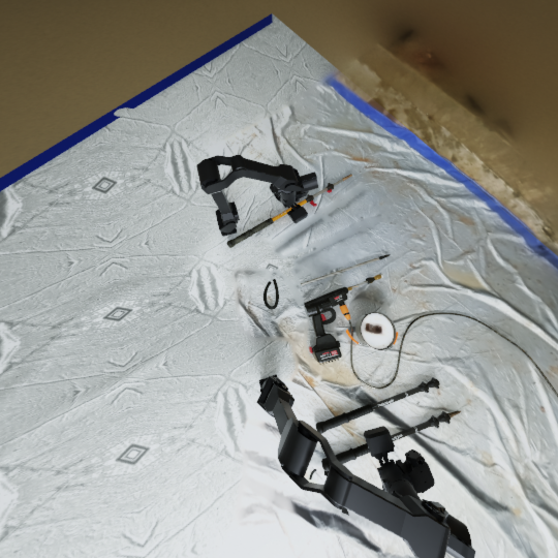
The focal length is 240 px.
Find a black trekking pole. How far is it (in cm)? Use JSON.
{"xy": [444, 417], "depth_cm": 80.5}
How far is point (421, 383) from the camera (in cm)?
84.2
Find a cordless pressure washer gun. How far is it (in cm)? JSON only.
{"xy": [330, 349], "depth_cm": 81.8}
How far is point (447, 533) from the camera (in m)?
0.405
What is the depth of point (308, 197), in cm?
105.2
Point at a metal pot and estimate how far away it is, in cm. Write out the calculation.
Position in the image: (384, 342)
Edges: (363, 344), (389, 318)
Apparent size = √((389 − 363)² + (344 − 318)²) = 37 px
Real size ≈ 13.7 cm
Distance = focal length × real size / apparent size = 240 × 13.7 / 37 = 88.9 cm
